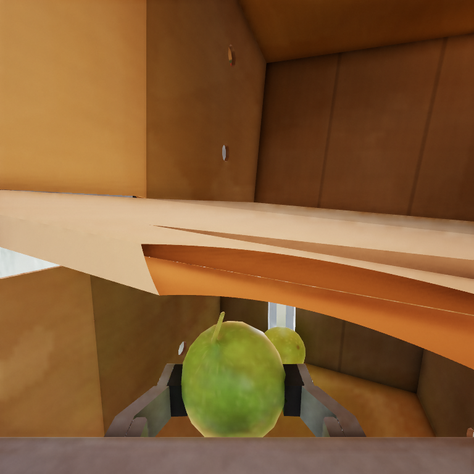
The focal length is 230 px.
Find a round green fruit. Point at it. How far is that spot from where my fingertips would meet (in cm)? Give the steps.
Where the fingertips would meet: at (235, 372), depth ≈ 13.0 cm
Round green fruit: at (231, 394), depth ≈ 9.4 cm
Forward = object depth - fingertip depth = 9.4 - 13.0 = -3.6 cm
Right of the fingertips ≈ -0.2 cm
Down from the fingertips ≈ -1.2 cm
Straight-line distance = √(forward² + right² + down²) = √((-3.6)² + (-0.2)² + (-1.2)²) = 3.8 cm
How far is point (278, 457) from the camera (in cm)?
7.1
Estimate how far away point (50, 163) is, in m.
0.08
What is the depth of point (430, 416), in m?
0.22
